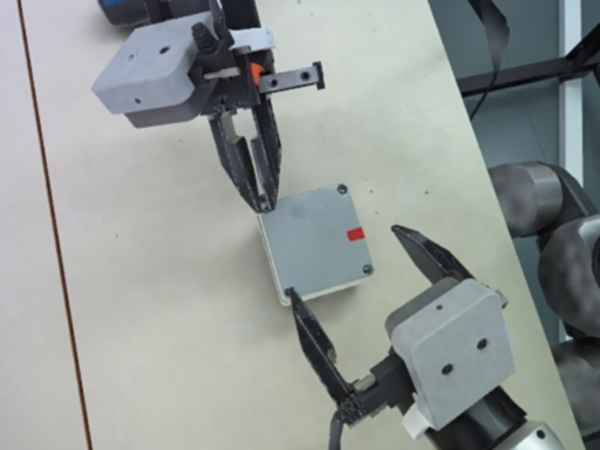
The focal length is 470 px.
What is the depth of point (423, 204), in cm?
45.0
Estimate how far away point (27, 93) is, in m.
0.42
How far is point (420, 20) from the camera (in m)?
0.50
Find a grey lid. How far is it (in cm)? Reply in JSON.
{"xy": [301, 250], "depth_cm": 36.3}
